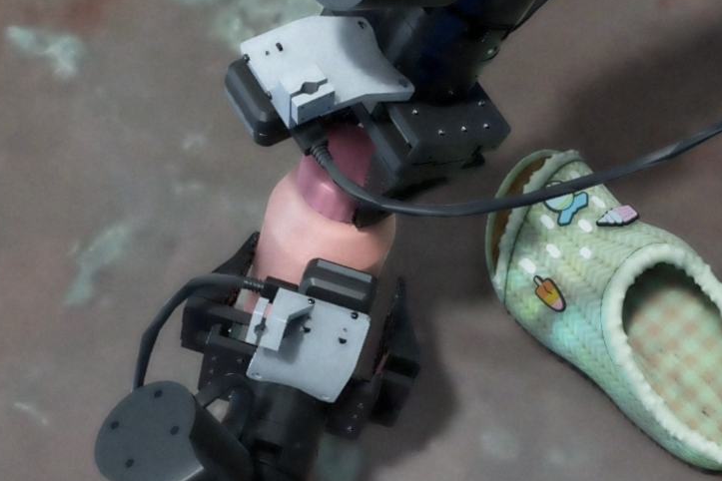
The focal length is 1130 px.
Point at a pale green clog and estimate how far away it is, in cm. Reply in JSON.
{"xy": [656, 298], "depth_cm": 78.7}
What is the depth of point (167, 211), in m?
0.896
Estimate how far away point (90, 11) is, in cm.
97.4
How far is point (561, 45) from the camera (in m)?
0.894
